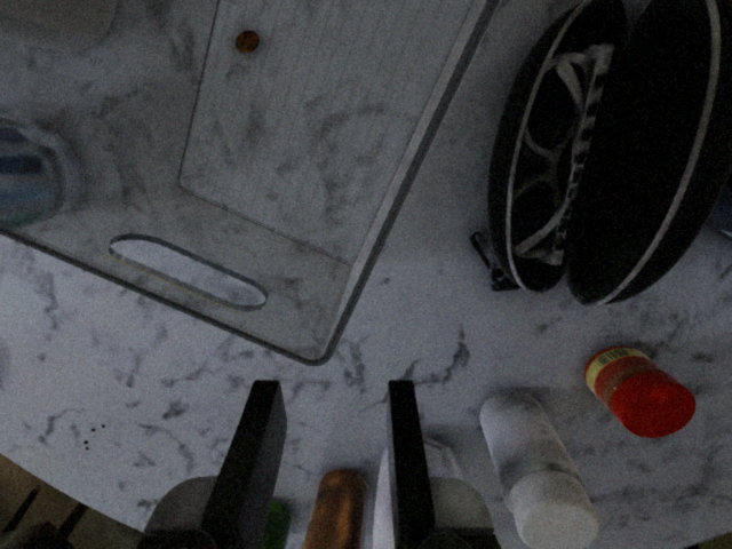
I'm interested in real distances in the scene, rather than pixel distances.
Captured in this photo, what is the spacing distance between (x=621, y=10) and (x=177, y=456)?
0.49 meters

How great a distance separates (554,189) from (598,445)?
23.2cm

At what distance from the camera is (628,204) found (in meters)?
0.21

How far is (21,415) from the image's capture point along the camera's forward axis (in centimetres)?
34.6

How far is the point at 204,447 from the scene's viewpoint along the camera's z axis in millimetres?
338

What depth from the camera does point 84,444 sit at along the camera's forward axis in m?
0.35

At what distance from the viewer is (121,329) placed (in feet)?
0.98

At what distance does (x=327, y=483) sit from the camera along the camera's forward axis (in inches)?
12.44

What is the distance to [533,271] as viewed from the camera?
0.24 meters

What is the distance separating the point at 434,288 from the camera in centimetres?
26.0

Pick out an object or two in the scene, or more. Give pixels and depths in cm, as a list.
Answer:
- white pill bottle (518, 453): 22.7 cm
- glasses (563, 102): 19.5 cm
- spice jar (618, 358): 24.7 cm
- brown sauce bottle (349, 490): 30.8 cm

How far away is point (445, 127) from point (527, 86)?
60 mm

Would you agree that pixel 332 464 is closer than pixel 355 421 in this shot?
No

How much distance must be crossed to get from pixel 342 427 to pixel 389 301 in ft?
0.44

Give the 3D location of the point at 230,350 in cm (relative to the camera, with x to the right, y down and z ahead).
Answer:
(-11.9, 6.7, 29.6)

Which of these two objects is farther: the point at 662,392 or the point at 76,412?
the point at 76,412

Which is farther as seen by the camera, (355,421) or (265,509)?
(355,421)

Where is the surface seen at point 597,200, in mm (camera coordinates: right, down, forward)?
(152, -48, 222)
